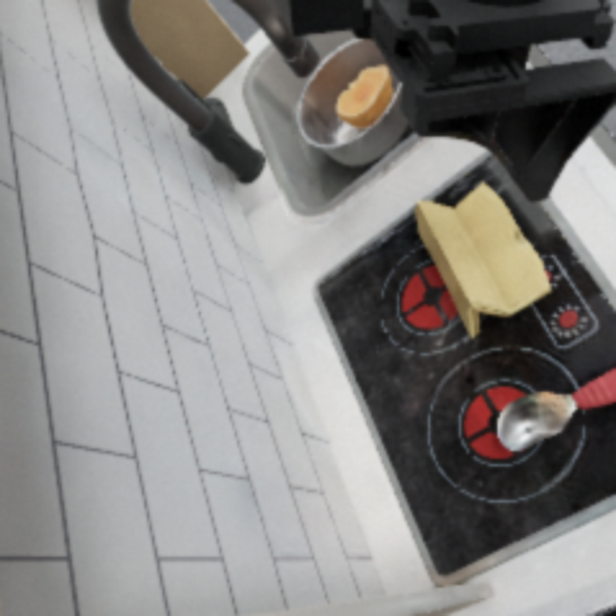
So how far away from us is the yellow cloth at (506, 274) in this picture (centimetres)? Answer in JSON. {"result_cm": 36.9}
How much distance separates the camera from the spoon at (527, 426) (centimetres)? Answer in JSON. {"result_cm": 31.5}
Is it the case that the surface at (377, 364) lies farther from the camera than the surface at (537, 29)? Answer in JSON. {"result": true}
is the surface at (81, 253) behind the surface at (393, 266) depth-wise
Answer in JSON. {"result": false}
